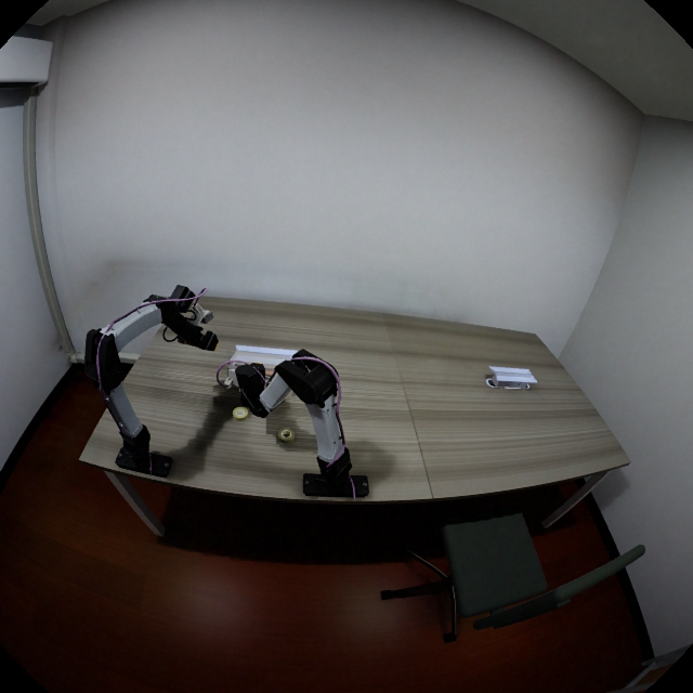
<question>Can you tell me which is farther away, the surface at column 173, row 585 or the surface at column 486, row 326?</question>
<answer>It's the surface at column 486, row 326.</answer>
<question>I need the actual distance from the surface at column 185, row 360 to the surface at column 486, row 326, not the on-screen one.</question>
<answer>They're about 1.81 meters apart.</answer>
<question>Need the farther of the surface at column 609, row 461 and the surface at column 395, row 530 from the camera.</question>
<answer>The surface at column 395, row 530 is the more distant one.</answer>
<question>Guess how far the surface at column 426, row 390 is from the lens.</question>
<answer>Looks like 1.35 meters.</answer>
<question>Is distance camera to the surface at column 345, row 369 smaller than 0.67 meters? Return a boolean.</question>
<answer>false</answer>
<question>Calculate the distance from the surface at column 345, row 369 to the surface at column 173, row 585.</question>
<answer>Around 1.36 meters, point to point.</answer>
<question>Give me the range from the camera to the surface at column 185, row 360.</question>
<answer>Somewhere near 1.26 meters.</answer>
